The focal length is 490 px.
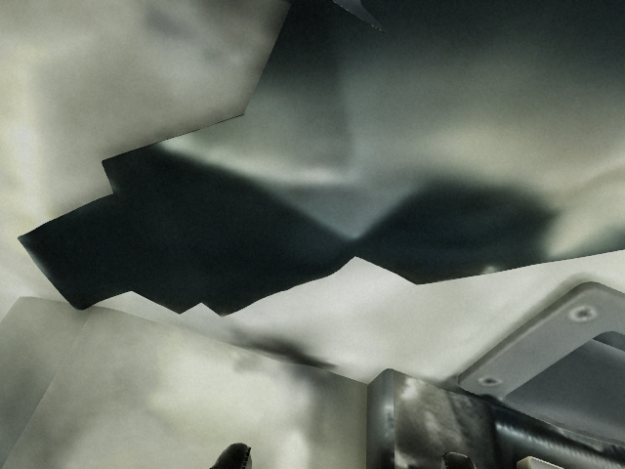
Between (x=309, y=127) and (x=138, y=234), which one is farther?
(x=138, y=234)

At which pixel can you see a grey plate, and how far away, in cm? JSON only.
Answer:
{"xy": [567, 350], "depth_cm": 15.0}

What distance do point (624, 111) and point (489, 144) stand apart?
25 millimetres

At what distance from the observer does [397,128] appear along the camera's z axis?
10.2 centimetres

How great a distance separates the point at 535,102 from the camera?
9.4 centimetres

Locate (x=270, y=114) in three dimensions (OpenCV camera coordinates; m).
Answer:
(-0.009, -0.026, 0.107)

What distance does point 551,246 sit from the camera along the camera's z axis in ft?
0.403

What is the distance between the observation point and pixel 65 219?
0.140 metres

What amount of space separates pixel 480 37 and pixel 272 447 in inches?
5.35

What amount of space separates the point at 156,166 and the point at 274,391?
0.095 m

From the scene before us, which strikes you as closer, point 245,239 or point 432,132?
point 432,132

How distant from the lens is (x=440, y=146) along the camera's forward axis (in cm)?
10.2

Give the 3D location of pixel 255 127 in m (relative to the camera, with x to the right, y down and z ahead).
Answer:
(-0.013, -0.024, 0.110)

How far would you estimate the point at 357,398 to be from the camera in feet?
0.588

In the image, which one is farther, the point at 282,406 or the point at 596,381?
the point at 596,381

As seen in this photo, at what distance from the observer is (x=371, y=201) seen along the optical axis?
117mm

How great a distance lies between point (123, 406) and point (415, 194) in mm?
113

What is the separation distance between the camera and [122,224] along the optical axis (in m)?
0.138
